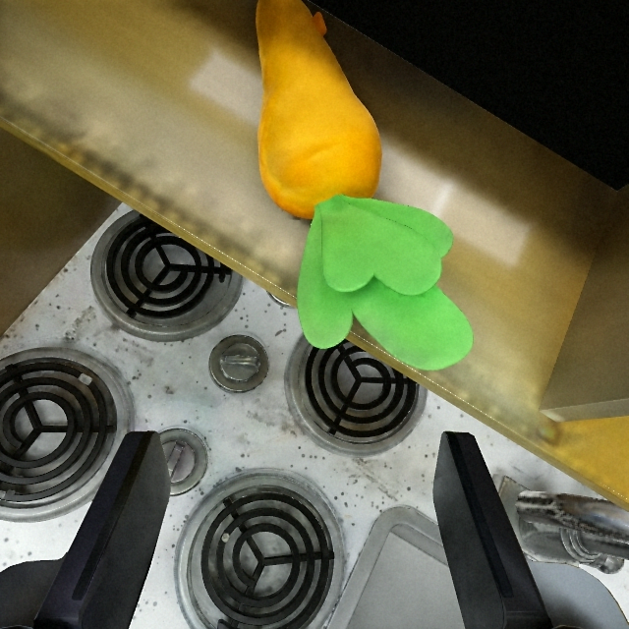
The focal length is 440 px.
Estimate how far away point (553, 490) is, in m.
0.415
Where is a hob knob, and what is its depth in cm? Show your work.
Position in the image: (245, 363)
Edges: (220, 362), (260, 362)
Size in the image = 260 − 220 = 40 px
Physical size ≈ 3.4 cm
Distance from the camera = focal length × physical size / size in the image = 440 × 3.4 / 40 = 37.4 cm
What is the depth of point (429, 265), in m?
0.112
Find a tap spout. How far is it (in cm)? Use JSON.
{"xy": [611, 532], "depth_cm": 22.8}
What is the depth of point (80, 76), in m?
0.174
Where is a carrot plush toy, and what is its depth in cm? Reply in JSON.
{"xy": [343, 155], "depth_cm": 14.2}
